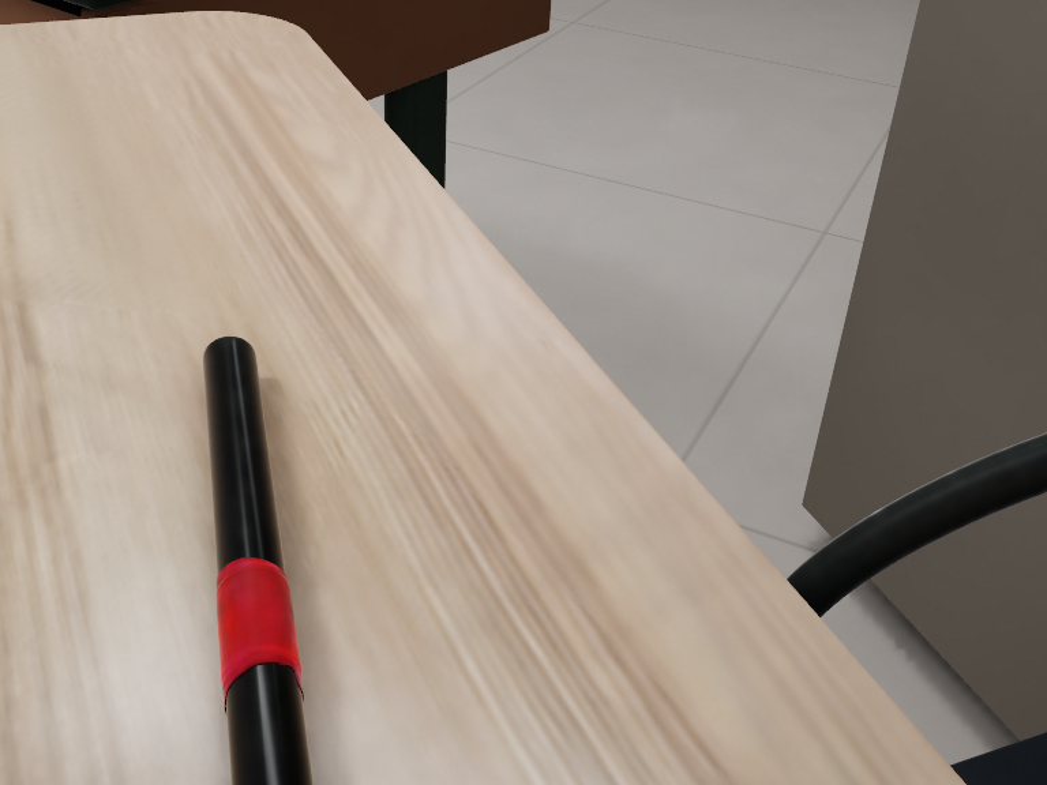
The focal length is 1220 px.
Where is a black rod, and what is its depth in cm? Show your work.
Location: (273, 690)
Edges: (216, 565), (283, 559)
Span in pixels = √((283 - 216)² + (565 - 559)²) = 67 px
Actual span ≈ 1.1 cm
Depth = focal length · actual span / span in pixels = 1220 · 1.1 / 67 = 20.0 cm
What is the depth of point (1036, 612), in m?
1.025
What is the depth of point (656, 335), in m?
1.706
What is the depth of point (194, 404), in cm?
26.3
